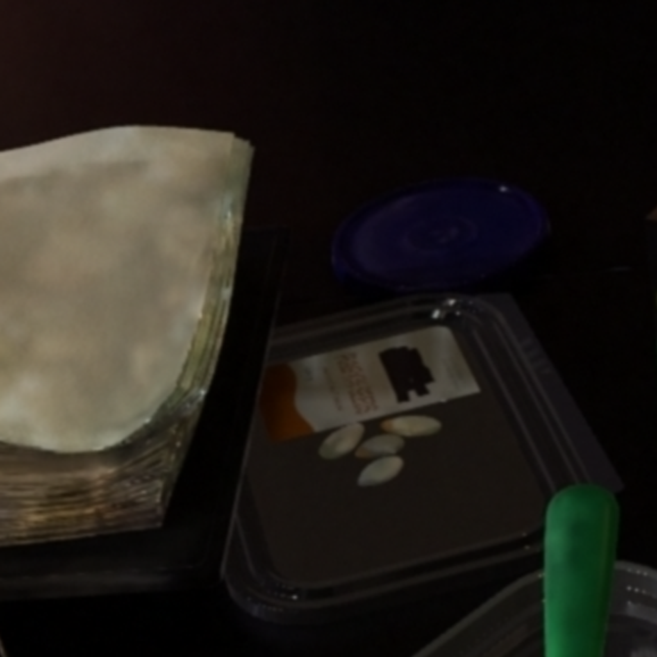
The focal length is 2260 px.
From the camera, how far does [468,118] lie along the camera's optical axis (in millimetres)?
1029

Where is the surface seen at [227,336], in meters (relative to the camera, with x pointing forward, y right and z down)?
(0.833, -0.037, 0.003)

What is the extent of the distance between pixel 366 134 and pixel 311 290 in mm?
132

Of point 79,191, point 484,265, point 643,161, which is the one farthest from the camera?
point 643,161

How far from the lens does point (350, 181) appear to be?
0.998m

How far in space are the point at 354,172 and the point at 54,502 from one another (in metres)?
0.310

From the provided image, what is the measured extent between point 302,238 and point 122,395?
235mm

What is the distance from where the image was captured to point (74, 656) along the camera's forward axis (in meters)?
0.755

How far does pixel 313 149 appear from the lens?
3.376 ft

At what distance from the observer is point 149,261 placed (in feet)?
2.613

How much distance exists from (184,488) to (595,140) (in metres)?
0.318

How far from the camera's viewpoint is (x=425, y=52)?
1.094m

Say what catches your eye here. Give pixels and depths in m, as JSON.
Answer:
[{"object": "dark slab", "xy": [220, 463], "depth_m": 0.766}]

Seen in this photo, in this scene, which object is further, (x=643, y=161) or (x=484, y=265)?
(x=643, y=161)

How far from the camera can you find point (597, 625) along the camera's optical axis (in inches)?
24.46

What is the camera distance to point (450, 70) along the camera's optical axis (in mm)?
1074

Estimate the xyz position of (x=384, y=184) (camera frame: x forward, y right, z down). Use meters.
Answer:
(0.990, 0.025, -0.063)
